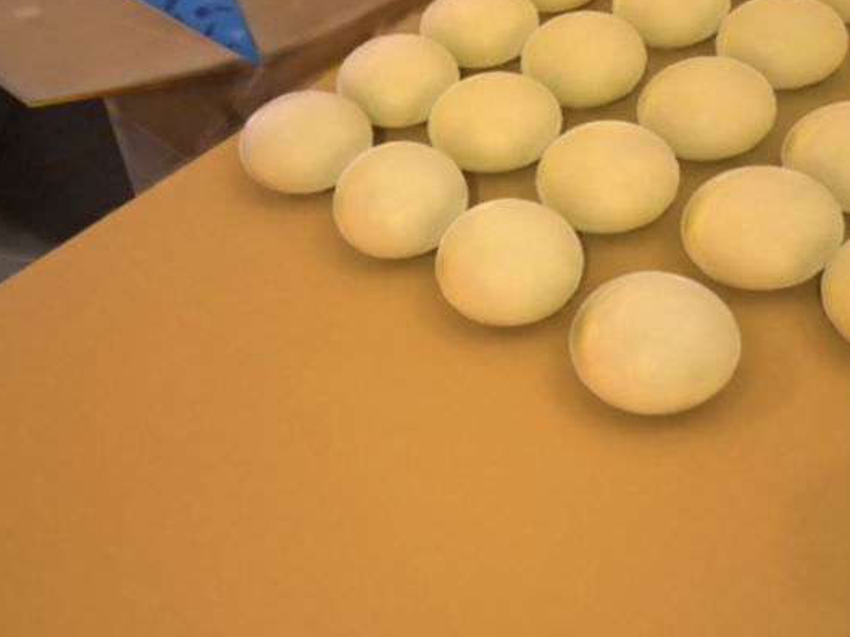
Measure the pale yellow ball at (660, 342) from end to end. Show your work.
Actual span ≈ 4.9 cm
Edge pixels: (569, 342), (740, 342)
Apparent span = 740 − 569 = 171 px
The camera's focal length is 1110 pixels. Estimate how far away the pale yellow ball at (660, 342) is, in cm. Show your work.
Depth = focal length × actual span / apparent span = 1110 × 4.9 / 171 = 31.8 cm
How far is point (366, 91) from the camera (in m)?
0.444
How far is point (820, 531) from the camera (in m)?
0.294
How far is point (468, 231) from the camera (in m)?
0.355
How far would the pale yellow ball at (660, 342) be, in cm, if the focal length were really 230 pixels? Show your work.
Depth = focal length × actual span / apparent span = 230 × 4.9 / 171 = 6.6 cm
